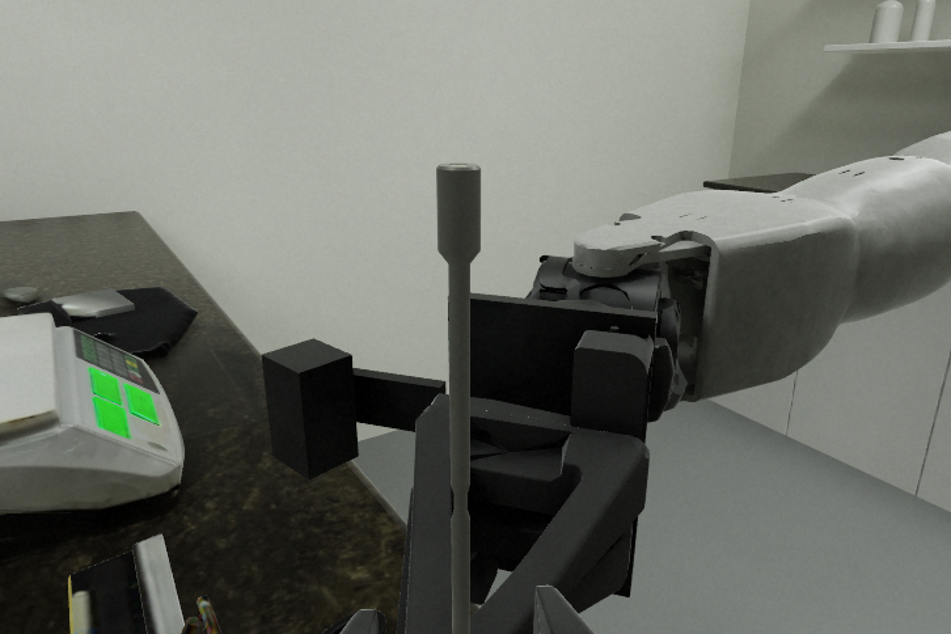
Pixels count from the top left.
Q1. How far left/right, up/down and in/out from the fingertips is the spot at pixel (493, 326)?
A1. Right by 13 mm, up by 11 mm, forward by 111 mm

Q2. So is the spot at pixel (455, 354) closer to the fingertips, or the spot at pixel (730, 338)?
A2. The spot at pixel (455, 354)

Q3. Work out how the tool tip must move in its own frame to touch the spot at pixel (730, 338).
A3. Right by 139 mm, down by 38 mm, forward by 219 mm

